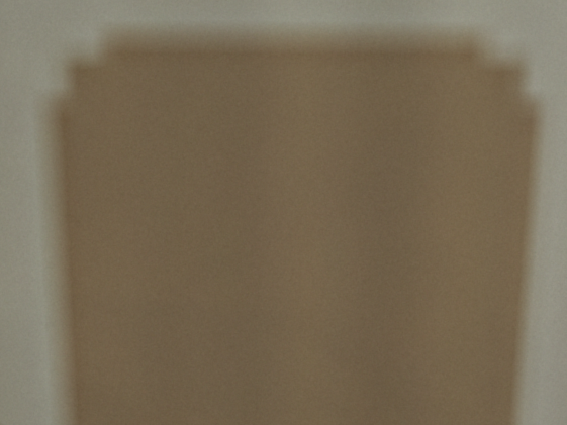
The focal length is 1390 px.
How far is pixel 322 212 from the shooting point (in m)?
0.05

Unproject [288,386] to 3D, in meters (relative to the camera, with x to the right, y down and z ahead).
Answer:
(0.000, 0.007, 0.056)

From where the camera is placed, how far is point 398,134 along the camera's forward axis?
0.05 metres

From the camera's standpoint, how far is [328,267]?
54mm

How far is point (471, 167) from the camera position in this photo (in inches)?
2.08

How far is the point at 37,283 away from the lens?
54mm

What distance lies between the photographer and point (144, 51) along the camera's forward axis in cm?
5.1

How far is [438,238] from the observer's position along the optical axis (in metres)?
0.05

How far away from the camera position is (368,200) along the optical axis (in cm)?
5.3

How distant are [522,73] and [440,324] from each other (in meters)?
0.01

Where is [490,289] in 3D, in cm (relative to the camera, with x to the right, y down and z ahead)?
(0.8, 0.3, 5.4)

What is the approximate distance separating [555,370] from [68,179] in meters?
0.02

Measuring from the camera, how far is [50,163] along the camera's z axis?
53 mm

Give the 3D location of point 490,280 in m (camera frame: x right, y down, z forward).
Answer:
(0.008, 0.003, 0.054)
